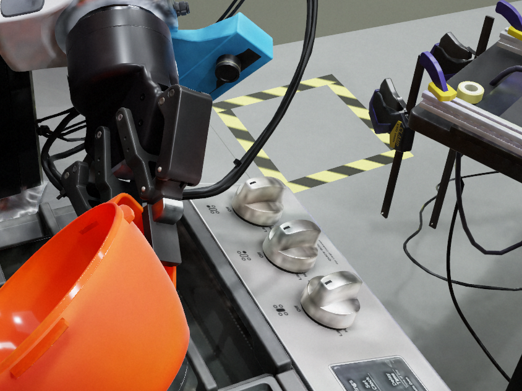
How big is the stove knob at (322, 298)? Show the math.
True size ≈ 5.1 cm
Edge pixels: (300, 297), (359, 301)
Size in pixels = √((359 - 300)² + (301 - 297)²) = 59 px
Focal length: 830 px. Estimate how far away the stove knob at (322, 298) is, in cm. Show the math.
Distance from the camera = focal length × true size / size in pixels = 830 × 5.1 / 59 = 71.7 cm
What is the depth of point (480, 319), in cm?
198.5
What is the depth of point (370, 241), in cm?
217.5
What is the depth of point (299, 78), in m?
0.63
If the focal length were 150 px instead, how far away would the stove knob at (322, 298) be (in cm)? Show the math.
Distance from the camera = focal length × true size / size in pixels = 150 × 5.1 / 59 = 13.0 cm
